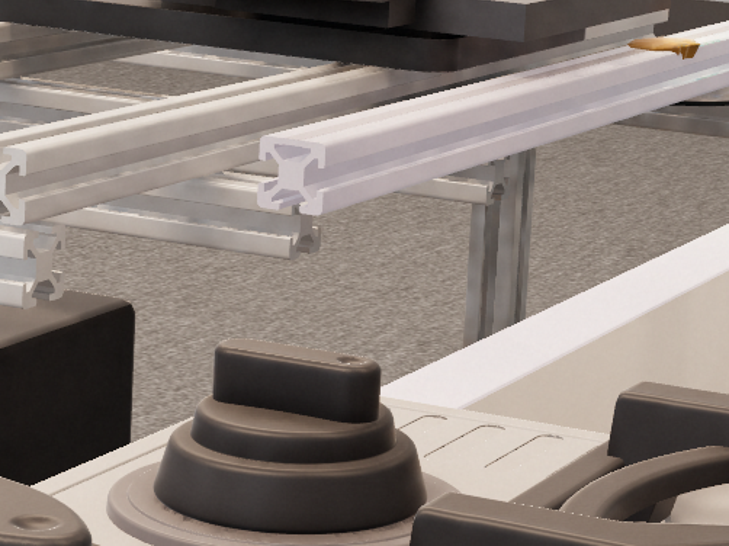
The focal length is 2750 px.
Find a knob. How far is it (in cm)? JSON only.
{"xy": [324, 445], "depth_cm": 35.4}
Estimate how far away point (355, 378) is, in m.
0.359
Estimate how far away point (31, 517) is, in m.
0.287
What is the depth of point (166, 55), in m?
1.154
